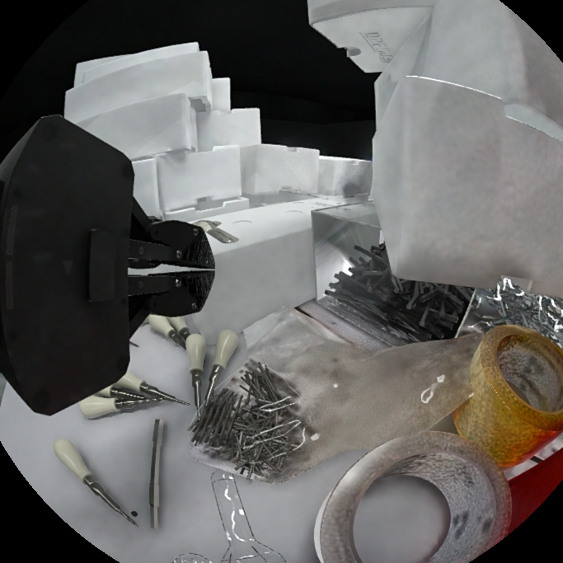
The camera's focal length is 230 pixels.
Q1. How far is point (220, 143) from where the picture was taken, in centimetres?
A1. 47.9 cm

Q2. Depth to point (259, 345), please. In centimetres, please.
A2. 25.0 cm

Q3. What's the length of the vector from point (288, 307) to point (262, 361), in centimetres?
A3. 8.8 cm

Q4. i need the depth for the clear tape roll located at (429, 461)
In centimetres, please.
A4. 8.7 cm

